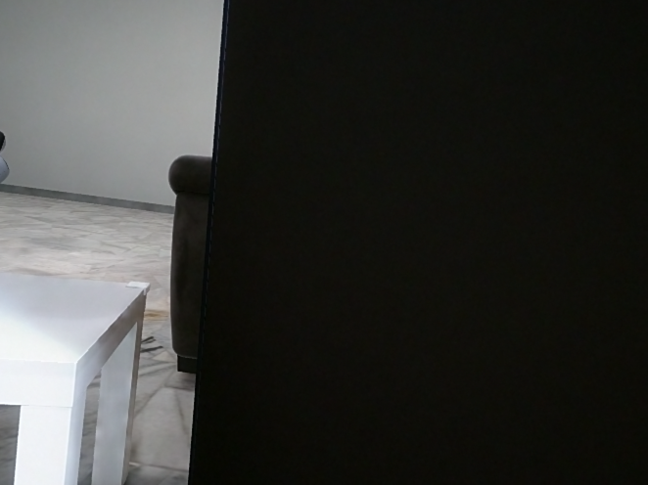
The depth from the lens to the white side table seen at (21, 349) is 452 millimetres.
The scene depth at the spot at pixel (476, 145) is 245 millimetres.
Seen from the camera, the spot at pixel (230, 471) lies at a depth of 339 millimetres.
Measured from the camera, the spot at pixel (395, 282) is 271 millimetres away.
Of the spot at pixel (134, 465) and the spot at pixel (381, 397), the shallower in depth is the spot at pixel (381, 397).
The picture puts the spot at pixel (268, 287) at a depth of 308 millimetres.
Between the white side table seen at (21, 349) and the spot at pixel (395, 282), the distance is 411 millimetres.
